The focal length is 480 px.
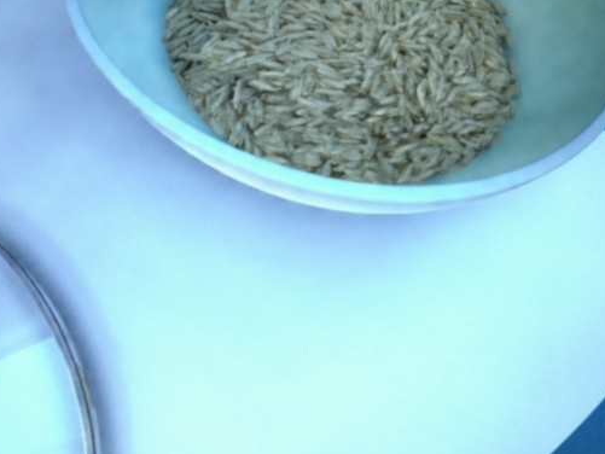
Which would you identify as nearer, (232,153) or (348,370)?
(232,153)

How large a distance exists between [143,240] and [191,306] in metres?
0.03

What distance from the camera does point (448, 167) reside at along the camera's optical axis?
12.6 cm

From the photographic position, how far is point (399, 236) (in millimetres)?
157

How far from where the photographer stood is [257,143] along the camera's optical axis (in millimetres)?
130

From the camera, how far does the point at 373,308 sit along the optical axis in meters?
0.15

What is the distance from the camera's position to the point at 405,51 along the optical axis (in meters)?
0.14

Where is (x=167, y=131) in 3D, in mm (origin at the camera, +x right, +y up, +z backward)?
(-24, 17, -83)

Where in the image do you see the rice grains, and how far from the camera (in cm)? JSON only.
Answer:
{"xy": [339, 21], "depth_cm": 14.6}

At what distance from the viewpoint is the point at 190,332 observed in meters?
0.15

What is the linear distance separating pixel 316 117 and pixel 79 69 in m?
0.10

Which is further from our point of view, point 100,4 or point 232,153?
point 100,4

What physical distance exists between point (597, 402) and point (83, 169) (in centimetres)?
20.4

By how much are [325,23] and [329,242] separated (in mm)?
71

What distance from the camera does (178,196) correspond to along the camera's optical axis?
0.16 meters

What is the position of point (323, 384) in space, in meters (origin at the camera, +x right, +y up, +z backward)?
(0.007, -0.049, -0.144)

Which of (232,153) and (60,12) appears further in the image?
(60,12)

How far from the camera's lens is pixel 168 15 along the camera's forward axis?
5.50 inches
